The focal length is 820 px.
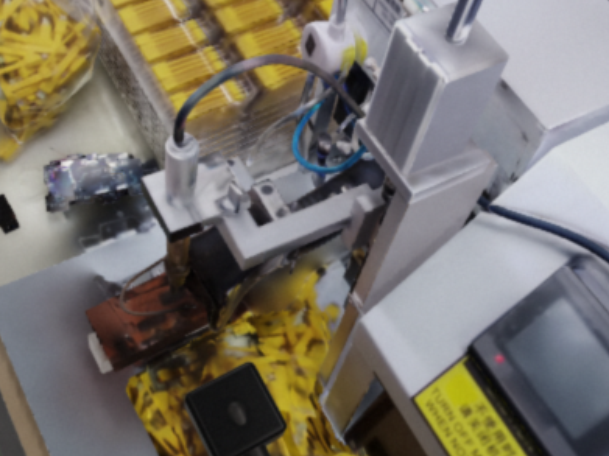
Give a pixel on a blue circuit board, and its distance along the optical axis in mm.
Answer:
[84, 170], 706 mm

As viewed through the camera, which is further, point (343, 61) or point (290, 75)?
point (290, 75)

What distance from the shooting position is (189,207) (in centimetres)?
46.0

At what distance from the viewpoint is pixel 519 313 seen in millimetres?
435

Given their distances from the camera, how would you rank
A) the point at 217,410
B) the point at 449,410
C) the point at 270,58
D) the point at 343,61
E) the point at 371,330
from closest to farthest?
the point at 270,58 → the point at 217,410 → the point at 449,410 → the point at 371,330 → the point at 343,61

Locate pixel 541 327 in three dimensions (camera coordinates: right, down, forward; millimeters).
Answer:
(122, 51, 428)

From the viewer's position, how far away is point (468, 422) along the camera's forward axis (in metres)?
0.459

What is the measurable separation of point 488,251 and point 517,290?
0.088ft

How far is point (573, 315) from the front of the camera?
0.418 m

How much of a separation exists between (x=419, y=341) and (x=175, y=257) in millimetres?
157

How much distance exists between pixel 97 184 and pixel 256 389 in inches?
12.80

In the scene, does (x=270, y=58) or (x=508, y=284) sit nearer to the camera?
(x=270, y=58)

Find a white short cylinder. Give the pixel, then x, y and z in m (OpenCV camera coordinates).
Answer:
(338, 45), at (0.023, -0.125, 0.559)

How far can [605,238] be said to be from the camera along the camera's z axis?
0.420 m

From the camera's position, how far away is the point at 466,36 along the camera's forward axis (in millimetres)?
361

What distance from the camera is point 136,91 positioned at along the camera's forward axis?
0.707m

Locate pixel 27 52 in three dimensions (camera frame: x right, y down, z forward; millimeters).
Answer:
(-239, -151, 693)

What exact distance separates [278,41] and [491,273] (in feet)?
1.156

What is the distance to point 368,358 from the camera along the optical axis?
1.679 feet
